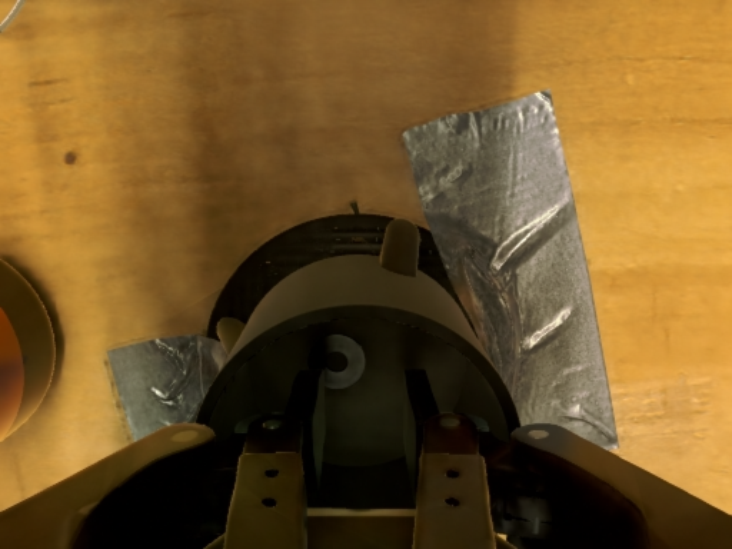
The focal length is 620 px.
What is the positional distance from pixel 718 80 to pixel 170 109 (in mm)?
174

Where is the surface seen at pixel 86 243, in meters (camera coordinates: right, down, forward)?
(-0.093, -0.010, 0.206)

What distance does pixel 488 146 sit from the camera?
7.88 inches

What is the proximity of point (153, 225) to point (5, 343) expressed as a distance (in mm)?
56

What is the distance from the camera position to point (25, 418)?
0.658ft

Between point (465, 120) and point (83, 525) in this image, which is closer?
point (83, 525)

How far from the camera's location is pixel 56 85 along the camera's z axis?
7.72 inches

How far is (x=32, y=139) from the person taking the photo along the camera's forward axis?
199mm

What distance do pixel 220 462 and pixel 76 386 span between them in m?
0.107

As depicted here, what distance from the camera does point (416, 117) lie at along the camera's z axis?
0.199 metres

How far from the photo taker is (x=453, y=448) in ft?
0.413

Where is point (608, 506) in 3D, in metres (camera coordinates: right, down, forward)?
(0.043, 0.041, 0.110)

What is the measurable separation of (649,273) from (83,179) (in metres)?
0.190

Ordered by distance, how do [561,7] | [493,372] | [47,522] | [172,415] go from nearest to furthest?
1. [47,522]
2. [493,372]
3. [561,7]
4. [172,415]

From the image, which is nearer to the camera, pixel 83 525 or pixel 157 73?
pixel 83 525

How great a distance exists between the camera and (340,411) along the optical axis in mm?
213

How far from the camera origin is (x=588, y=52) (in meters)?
0.195
